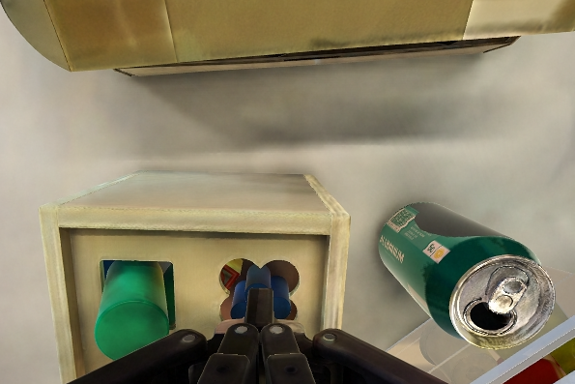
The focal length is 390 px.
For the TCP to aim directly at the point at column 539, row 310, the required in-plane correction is 14.8cm right and 1.1cm down.
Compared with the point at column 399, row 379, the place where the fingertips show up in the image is higher.
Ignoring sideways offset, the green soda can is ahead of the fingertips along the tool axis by 1.8cm.
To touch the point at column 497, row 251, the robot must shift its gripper 12.1cm right, 2.1cm up and 2.0cm forward.
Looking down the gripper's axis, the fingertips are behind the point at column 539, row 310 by 1.8cm.
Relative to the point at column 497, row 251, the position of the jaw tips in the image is lower.
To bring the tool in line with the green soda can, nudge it right.
